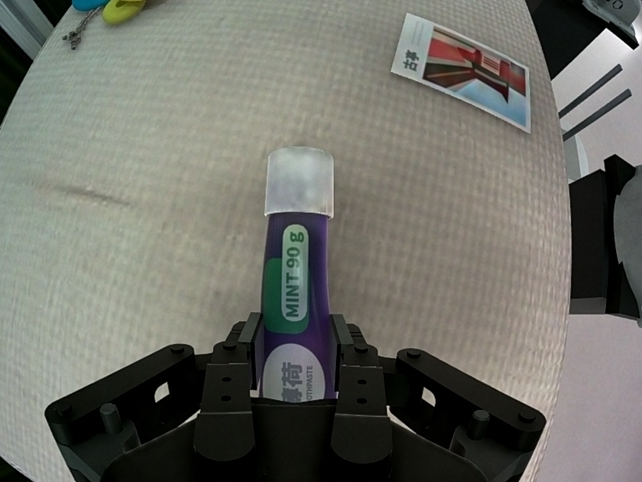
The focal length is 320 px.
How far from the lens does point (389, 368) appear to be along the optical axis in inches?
4.16

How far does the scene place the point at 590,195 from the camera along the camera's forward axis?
10.45 inches

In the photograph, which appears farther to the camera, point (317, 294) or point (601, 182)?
point (601, 182)

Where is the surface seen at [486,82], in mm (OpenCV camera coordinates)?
(157, -150, 251)

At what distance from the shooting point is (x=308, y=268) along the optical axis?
142 millimetres

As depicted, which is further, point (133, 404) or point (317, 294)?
point (317, 294)

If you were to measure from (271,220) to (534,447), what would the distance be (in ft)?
0.440

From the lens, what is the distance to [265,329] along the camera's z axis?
14.5 cm

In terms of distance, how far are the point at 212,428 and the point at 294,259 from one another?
0.092 meters

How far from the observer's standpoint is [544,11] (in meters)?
0.370

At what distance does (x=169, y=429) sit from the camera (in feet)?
0.281

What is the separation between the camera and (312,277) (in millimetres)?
142

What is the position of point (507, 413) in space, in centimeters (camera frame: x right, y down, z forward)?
(5.0, 4.6, 6.7)

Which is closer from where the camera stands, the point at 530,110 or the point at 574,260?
the point at 530,110

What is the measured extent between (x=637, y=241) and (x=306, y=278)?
30.9 centimetres

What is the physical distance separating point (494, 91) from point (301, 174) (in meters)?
0.232

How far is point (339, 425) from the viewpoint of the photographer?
5.8cm

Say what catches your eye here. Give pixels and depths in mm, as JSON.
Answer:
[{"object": "colourful discs", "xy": [89, 3], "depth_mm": 239}]
